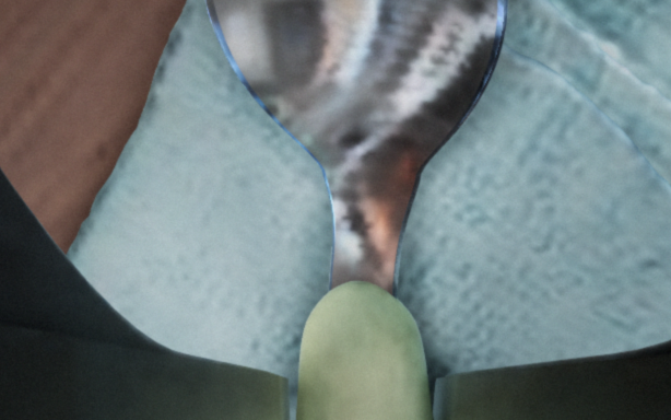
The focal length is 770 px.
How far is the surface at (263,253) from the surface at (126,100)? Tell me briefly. Looks like 0.029 m.
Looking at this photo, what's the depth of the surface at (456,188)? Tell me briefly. 0.092 m or so.
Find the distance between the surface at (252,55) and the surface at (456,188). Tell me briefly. Just about 0.029 m.
